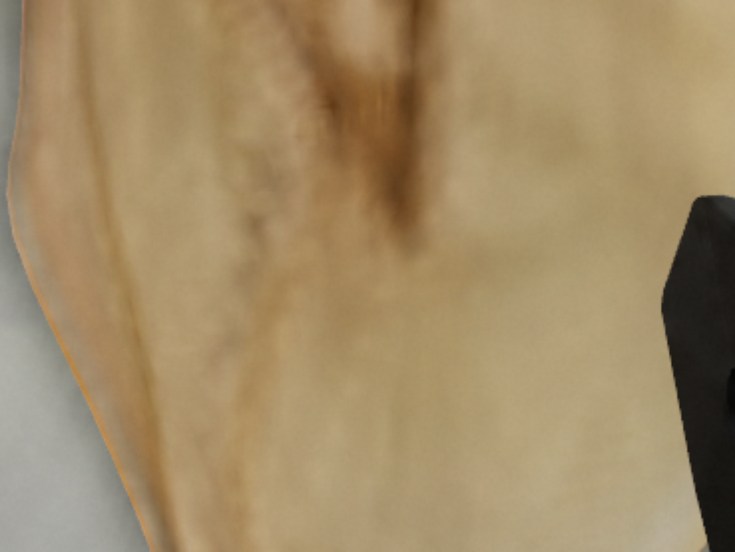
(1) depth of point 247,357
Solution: 6.1 inches
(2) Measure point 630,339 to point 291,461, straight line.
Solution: 2.0 inches
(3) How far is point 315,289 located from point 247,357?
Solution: 0.6 inches
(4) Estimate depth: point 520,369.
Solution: 5.9 inches
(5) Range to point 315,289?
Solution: 5.8 inches
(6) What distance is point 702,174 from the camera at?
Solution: 5.8 inches
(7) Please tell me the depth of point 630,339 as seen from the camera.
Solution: 5.9 inches
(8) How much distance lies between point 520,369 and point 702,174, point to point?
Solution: 1.4 inches
